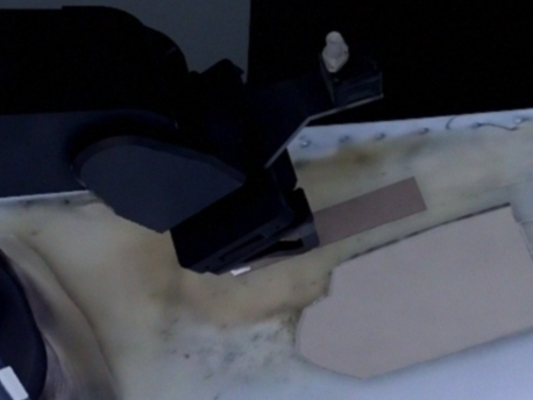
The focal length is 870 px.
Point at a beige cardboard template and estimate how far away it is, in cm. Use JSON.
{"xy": [439, 277], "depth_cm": 52.9}
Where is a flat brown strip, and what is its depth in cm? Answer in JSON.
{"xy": [399, 199], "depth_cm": 55.6}
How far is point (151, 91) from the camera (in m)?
0.366
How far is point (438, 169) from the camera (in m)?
0.563
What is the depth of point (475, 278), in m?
0.525
